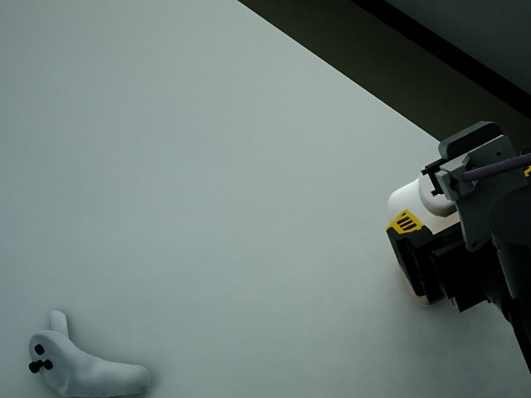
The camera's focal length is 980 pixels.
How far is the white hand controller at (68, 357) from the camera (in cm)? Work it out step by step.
Physical size ≈ 10.7 cm
Endpoints: (33, 334), (122, 394)
Apparent size = √((122 − 33)² + (394 − 334)²) = 107 px
Depth = focal length × physical size / apparent size = 980 × 10.7 / 107 = 98.0 cm
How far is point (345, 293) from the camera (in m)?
0.985
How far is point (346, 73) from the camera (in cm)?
191.9
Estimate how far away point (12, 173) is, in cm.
110.0
